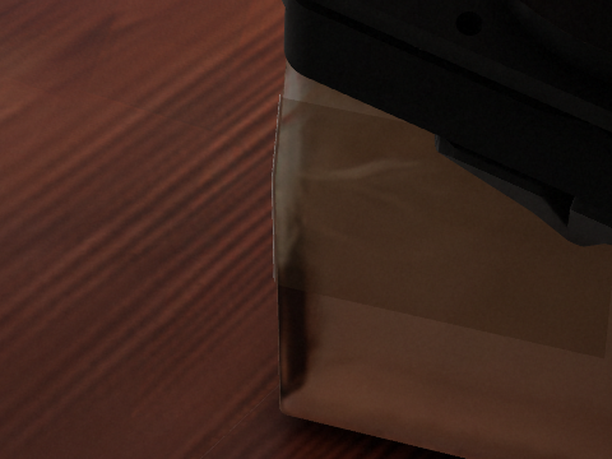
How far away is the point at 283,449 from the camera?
0.57 m

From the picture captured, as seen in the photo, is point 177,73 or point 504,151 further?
point 177,73

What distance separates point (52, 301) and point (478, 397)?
0.386 ft

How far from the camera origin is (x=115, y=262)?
0.64 metres

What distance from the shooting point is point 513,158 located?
41.7 centimetres

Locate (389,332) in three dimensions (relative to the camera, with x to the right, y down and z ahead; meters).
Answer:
(0.017, 0.021, 0.558)

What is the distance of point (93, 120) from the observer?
0.71 meters

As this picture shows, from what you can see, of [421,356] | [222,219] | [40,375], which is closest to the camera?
[421,356]

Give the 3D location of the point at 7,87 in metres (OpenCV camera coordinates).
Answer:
(-0.080, -0.038, 0.726)

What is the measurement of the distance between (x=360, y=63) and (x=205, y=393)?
190 mm

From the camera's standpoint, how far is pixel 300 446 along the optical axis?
1.882ft

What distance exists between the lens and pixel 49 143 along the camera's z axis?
69.7cm

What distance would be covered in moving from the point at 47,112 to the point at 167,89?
3.4 centimetres

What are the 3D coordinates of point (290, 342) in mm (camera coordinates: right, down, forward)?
(-3, 24, 568)

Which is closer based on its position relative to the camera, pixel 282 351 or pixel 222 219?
pixel 282 351

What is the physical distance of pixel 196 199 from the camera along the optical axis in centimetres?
67.2

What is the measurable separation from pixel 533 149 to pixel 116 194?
10.70 inches

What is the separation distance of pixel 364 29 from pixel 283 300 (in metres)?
0.17

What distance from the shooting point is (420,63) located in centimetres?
40.7

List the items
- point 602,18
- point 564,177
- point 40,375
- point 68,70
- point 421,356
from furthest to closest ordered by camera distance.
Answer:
point 68,70 → point 40,375 → point 421,356 → point 564,177 → point 602,18

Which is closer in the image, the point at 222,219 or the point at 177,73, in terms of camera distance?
the point at 222,219

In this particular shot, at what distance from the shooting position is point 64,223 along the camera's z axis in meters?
0.66

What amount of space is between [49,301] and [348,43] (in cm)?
23.0
